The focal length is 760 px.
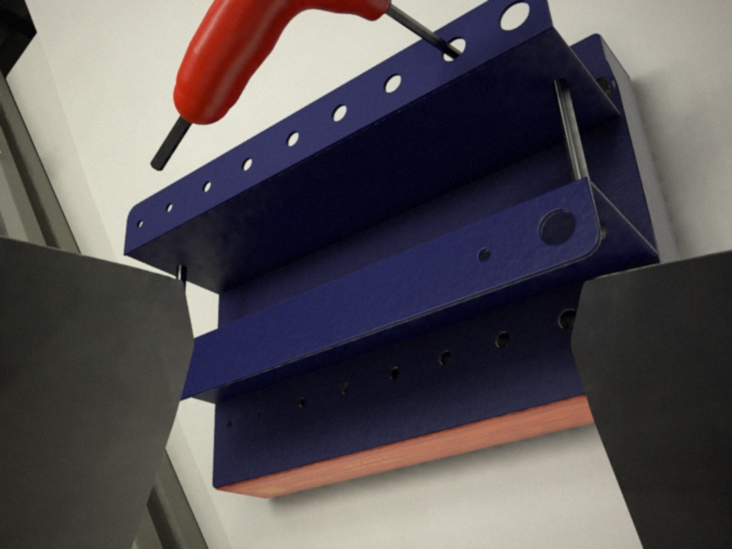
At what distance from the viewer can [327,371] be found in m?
0.28

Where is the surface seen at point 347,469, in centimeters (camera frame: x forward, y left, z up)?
(28.3, 0.7, -7.2)

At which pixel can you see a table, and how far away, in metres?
(82,207), 0.516 metres

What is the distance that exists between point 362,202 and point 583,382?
0.607 feet

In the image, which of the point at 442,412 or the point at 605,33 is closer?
the point at 442,412

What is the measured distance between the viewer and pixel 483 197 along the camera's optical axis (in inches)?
10.52

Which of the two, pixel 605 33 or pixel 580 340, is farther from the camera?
pixel 605 33

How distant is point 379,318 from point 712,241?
0.12 metres

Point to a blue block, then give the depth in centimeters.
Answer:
[295, 269], 31.5 centimeters

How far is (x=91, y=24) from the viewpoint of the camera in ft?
1.99

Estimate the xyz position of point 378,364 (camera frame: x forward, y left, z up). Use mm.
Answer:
(271, -4, -32)

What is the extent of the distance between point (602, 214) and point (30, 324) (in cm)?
16.6

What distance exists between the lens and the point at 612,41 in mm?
294

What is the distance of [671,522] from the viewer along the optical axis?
7.6 centimetres

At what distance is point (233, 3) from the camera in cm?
18.1

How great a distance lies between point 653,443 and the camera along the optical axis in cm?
8.0

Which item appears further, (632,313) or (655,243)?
(655,243)

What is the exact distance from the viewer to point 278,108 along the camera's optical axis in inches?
16.33

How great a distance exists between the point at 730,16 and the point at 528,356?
0.14m
